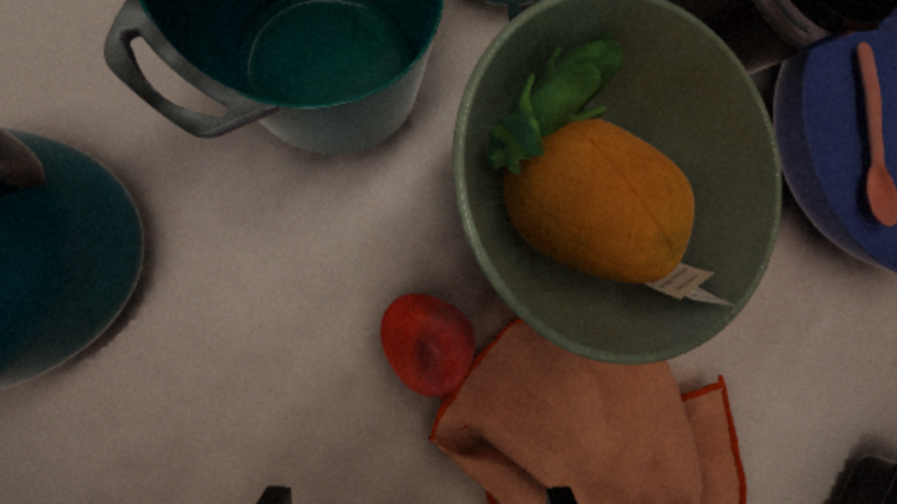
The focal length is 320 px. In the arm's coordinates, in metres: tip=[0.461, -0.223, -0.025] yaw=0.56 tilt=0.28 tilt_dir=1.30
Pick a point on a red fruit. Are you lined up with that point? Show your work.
Red fruit: pixel (425, 355)
Going straight down, the gripper lands at: (406, 385)
Gap right in the picture ≈ 0.008 m
Gap up in the picture ≈ 0.020 m
Picture right, in the arm's axes = (cos(yaw), sin(yaw)) = (cos(0.56), sin(0.56)) = (0.847, 0.531)
Picture up, in the arm's axes = (-sin(yaw), cos(yaw)) = (-0.531, 0.847)
Move = gap right × picture right + gap up × picture up = 0.008 × (0.847, 0.531) + 0.020 × (-0.531, 0.847) = (-0.004, 0.021) m
Goal = tip + move = (0.461, -0.223) + (-0.004, 0.021) = (0.457, -0.202) m
Distance to move = √((-0.004)² + 0.021²) = 0.021 m
Lined up (within 0.02 m)? 0.021 ≥ 0.02, so no
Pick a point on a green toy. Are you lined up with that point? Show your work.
Green toy: pixel (591, 74)
Going straight down, the gripper lands at: (406, 385)
Gap right in the picture ≈ 0.077 m
Gap up in the picture ≈ 0.149 m
Picture right, in the arm's axes = (cos(yaw), sin(yaw)) = (cos(0.56), sin(0.56)) = (0.847, 0.531)
Picture up, in the arm's axes = (-sin(yaw), cos(yaw)) = (-0.531, 0.847)
Move = gap right × picture right + gap up × picture up = 0.077 × (0.847, 0.531) + 0.149 × (-0.531, 0.847) = (-0.014, 0.167) m
Goal = tip + move = (0.461, -0.223) + (-0.014, 0.167) = (0.447, -0.056) m
Distance to move = √((-0.014)² + 0.167²) = 0.168 m
Lined up (within 0.02 m)? 0.168 ≥ 0.02, so no
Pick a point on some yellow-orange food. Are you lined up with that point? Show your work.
Yellow-orange food: pixel (588, 193)
Going straight down, the gripper lands at: (406, 385)
Gap right in the picture ≈ 0.078 m
Gap up in the picture ≈ 0.096 m
Picture right, in the arm's axes = (cos(yaw), sin(yaw)) = (cos(0.56), sin(0.56)) = (0.847, 0.531)
Picture up, in the arm's axes = (-sin(yaw), cos(yaw)) = (-0.531, 0.847)
Move = gap right × picture right + gap up × picture up = 0.078 × (0.847, 0.531) + 0.096 × (-0.531, 0.847) = (0.015, 0.123) m
Goal = tip + move = (0.461, -0.223) + (0.015, 0.123) = (0.476, -0.100) m
Distance to move = √(0.015² + 0.123²) = 0.124 m
Lined up (within 0.02 m)? 0.124 ≥ 0.02, so no
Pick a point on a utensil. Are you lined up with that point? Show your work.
Utensil: pixel (886, 215)
Going straight down, the gripper lands at: (406, 385)
Gap right in the picture ≈ 0.419 m
Gap up in the picture ≈ 0.095 m
Picture right, in the arm's axes = (cos(yaw), sin(yaw)) = (cos(0.56), sin(0.56)) = (0.847, 0.531)
Picture up, in the arm's axes = (-sin(yaw), cos(yaw)) = (-0.531, 0.847)
Move = gap right × picture right + gap up × picture up = 0.419 × (0.847, 0.531) + 0.095 × (-0.531, 0.847) = (0.304, 0.303) m
Goal = tip + move = (0.461, -0.223) + (0.304, 0.303) = (0.765, 0.080) m
Distance to move = √(0.304² + 0.303²) = 0.429 m
Lined up (within 0.02 m)? 0.429 ≥ 0.02, so no
